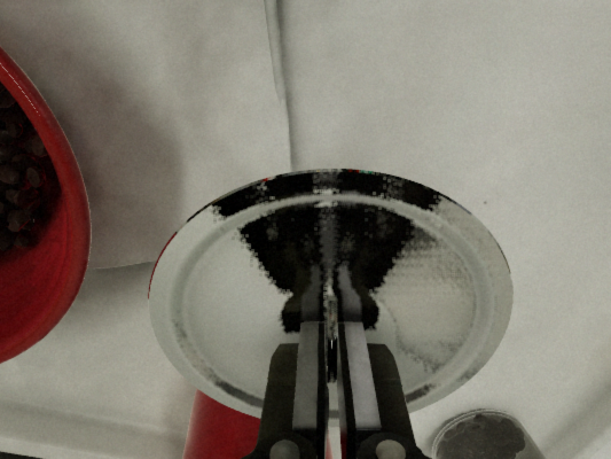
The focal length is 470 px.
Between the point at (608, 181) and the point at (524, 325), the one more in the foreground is the point at (608, 181).
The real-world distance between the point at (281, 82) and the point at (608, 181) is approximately 177 mm.
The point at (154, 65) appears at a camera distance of 191 mm.
